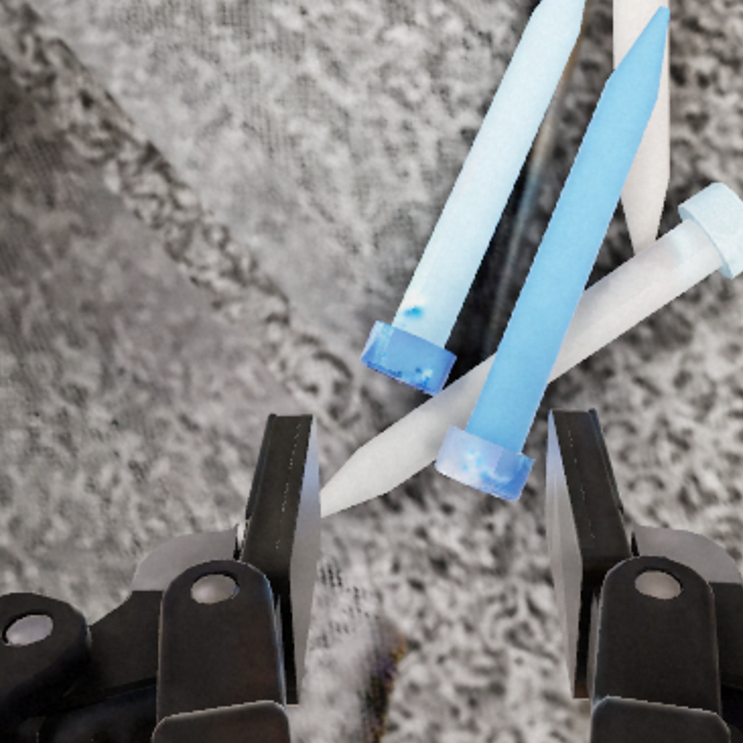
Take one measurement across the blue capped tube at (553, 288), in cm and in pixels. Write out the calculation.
Real size ≈ 12.5 cm
Endpoints: (474, 487), (665, 8)
Size in pixels = √((665 - 474)² + (487 - 8)²) = 516 px
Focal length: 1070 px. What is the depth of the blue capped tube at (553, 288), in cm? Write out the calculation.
Distance from the camera = focal length · real size / size in pixels = 1070 · 12.5 / 516 = 25.9 cm
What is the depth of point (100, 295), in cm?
28.3
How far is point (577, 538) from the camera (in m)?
0.128
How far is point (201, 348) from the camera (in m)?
0.280
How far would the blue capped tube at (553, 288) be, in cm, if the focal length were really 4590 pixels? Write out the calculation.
Distance from the camera = focal length · real size / size in pixels = 4590 · 12.5 / 516 = 111.2 cm
